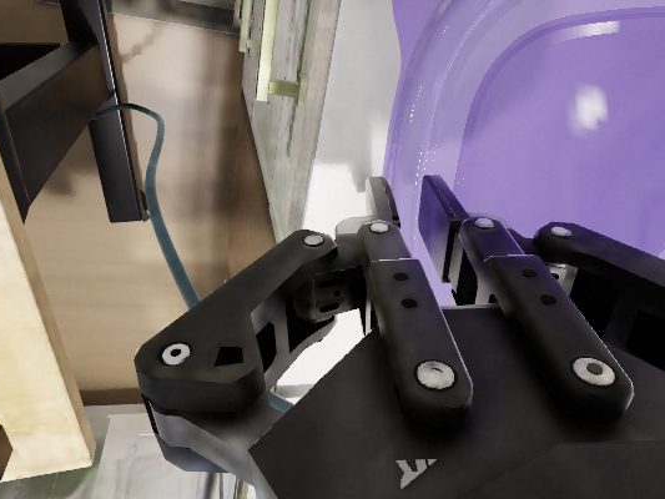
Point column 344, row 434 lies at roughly 3 in from the camera.
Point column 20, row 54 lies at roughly 31 in from the camera.
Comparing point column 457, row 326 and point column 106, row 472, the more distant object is point column 106, row 472.
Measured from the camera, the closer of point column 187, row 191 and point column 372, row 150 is point column 372, row 150.
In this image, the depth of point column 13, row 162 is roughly 16 in.
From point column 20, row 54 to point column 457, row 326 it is 38 in.
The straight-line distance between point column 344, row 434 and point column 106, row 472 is 50 in.
